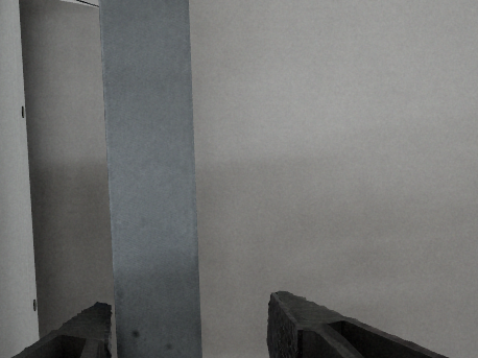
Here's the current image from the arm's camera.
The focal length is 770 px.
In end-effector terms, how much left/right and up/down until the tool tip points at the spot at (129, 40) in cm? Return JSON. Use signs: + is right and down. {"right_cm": -1, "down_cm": -6}
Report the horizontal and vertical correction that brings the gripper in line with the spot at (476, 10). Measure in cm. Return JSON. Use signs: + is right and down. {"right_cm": 9, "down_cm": -4}
